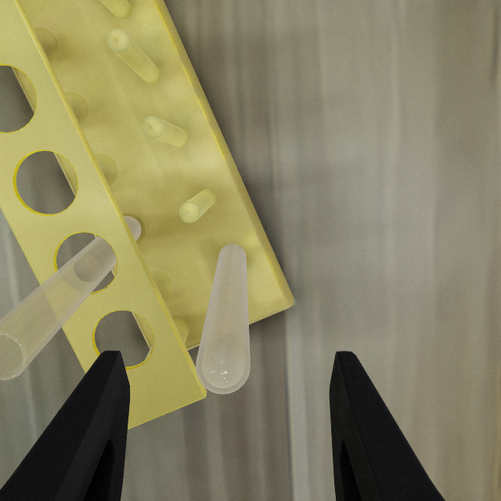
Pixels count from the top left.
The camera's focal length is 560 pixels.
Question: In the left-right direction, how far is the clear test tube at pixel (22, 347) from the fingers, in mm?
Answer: left by 53 mm

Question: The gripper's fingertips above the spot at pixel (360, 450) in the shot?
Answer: yes

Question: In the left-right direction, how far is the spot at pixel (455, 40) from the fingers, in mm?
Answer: right by 104 mm

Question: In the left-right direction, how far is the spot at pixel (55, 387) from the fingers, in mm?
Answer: left by 102 mm

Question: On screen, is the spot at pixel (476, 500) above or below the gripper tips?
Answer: below

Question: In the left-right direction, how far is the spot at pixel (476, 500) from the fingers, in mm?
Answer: right by 132 mm

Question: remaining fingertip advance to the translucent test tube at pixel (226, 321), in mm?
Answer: roughly 35 mm

